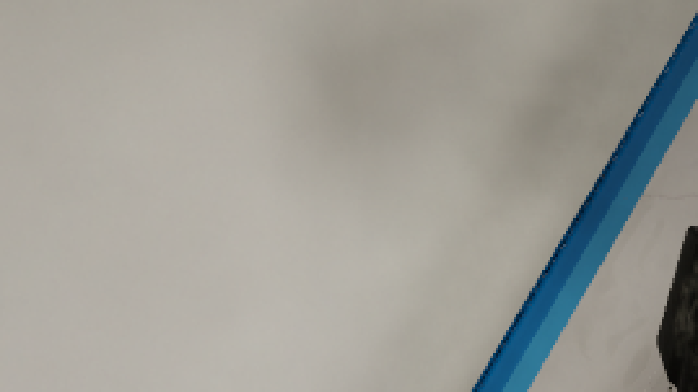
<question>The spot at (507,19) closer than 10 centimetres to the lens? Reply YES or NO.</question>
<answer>NO</answer>
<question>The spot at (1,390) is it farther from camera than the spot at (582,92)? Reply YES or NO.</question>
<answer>NO</answer>
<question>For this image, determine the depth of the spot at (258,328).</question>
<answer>23.4 centimetres</answer>
